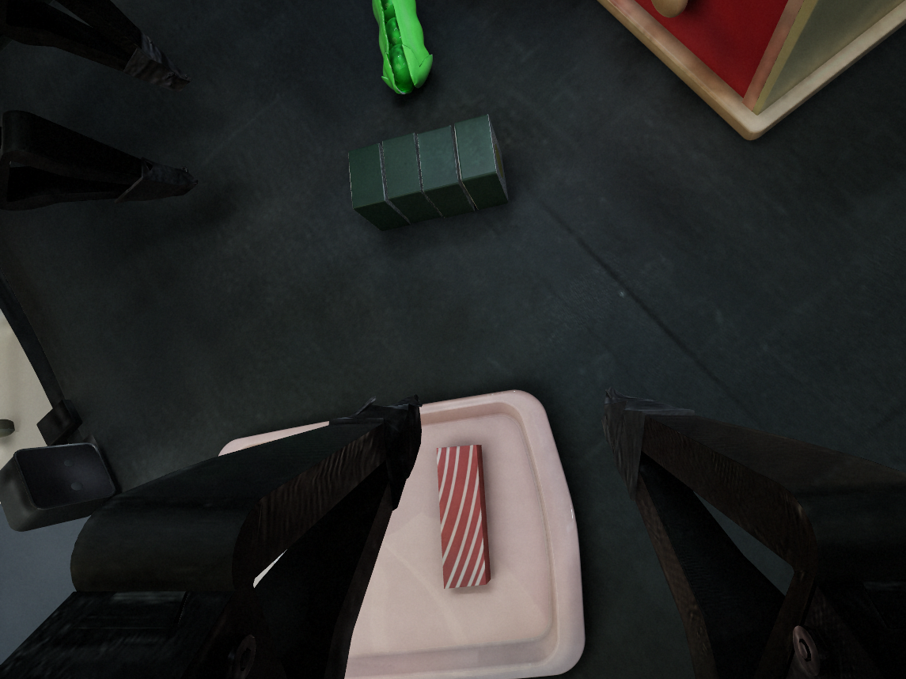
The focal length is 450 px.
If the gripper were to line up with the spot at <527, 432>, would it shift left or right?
right

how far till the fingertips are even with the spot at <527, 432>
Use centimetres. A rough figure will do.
9 cm

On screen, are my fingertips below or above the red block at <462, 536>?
above

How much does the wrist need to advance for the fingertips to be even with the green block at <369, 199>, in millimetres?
164 mm

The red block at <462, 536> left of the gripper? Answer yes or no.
yes

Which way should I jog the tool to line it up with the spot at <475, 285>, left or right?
left

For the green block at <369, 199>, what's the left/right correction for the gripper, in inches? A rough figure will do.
left: 3 in

